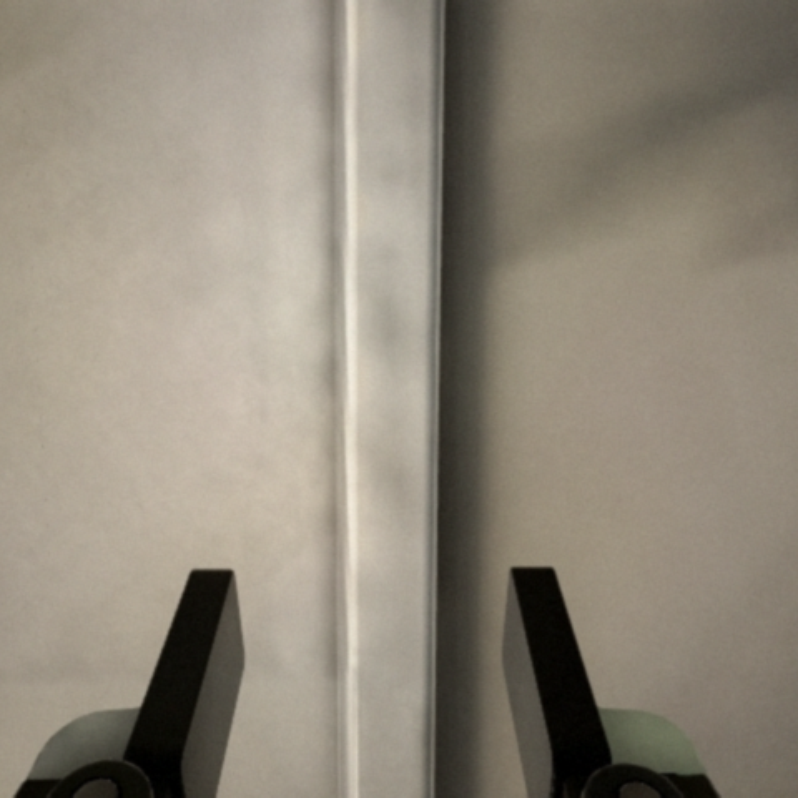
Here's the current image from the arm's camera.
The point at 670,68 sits 144 mm from the gripper's fingertips.
